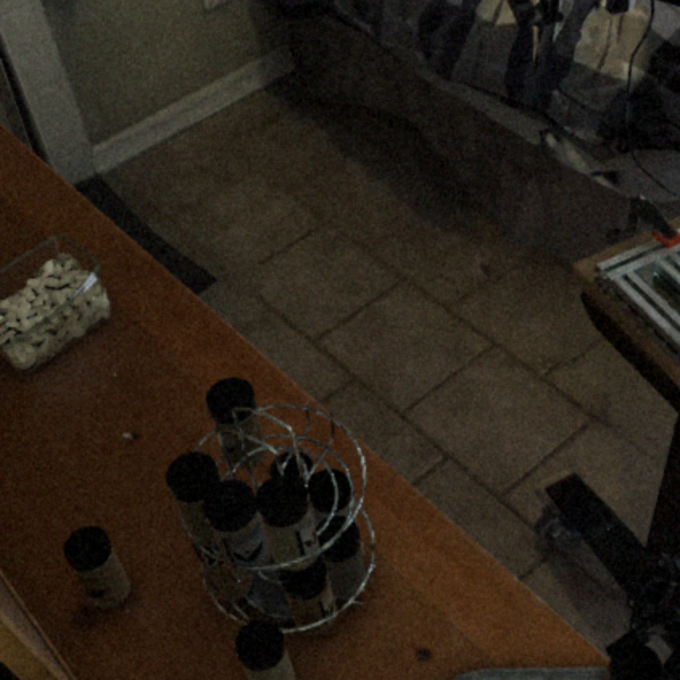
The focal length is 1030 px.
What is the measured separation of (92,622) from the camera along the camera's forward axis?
106.3 centimetres

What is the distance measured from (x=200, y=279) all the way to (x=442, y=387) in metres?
0.72

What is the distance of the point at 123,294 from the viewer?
1389 millimetres

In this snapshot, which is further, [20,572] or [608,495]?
[608,495]

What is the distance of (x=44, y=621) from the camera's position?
107.0cm

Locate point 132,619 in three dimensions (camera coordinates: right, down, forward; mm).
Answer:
(-213, 288, 1061)

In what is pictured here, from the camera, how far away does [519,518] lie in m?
2.10

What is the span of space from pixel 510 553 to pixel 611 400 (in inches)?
18.00

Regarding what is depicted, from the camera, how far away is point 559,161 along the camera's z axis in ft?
8.05

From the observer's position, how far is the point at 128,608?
1.07 meters

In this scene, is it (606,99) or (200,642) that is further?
(606,99)

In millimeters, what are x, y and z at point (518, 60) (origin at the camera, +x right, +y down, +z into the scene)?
(406, -636, 2345)

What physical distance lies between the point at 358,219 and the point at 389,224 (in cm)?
8.6

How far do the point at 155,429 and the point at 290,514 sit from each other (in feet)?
1.37

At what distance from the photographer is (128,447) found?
47.76 inches

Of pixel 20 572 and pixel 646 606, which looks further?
pixel 20 572

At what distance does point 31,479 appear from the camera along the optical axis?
3.922 feet
